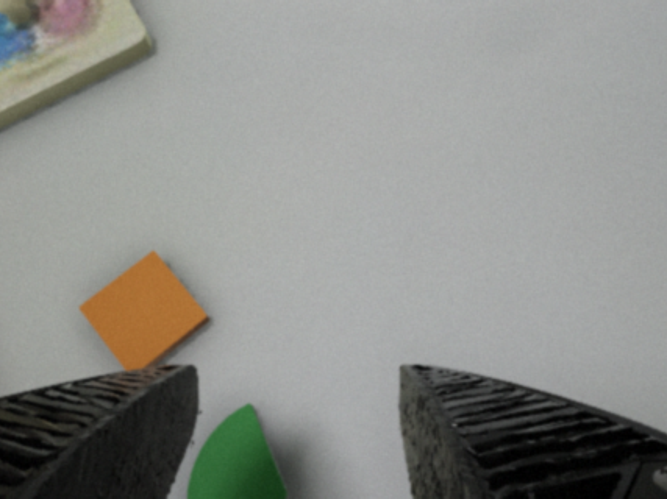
1. Measure the straight-line distance from the surface at 506,496 to the surface at 114,399. Reply in plain English.
Straight line: 5.5 centimeters.
2. Measure the straight-line distance from the surface at 127,345 to the surface at 164,322. Reply in plain English.
Straight line: 1.2 centimeters.
3. Measure the straight-line distance from the surface at 650,470 to the surface at 442,443. Reply in plain English.
Straight line: 2.2 centimeters.
